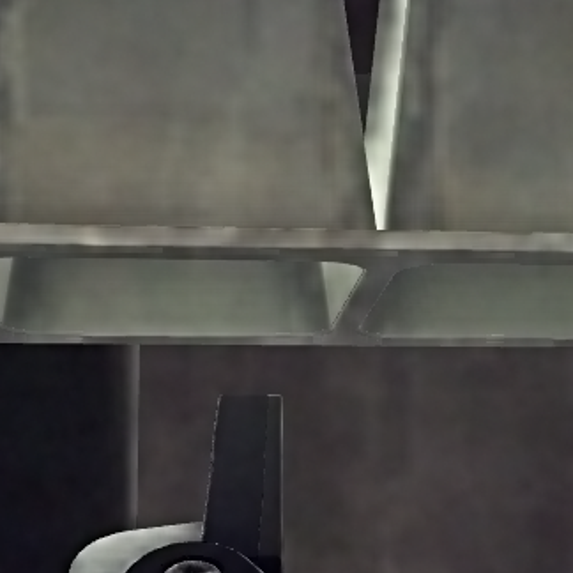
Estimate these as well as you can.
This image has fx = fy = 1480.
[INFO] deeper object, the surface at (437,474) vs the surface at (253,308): the surface at (437,474)
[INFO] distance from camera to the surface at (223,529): 13.1 cm
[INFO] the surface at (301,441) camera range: 37.1 cm
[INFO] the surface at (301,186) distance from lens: 14.6 cm
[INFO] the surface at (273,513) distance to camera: 13.4 cm
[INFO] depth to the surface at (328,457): 36.8 cm
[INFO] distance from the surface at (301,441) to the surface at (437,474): 3.6 cm
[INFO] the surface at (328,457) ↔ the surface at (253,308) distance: 18.9 cm
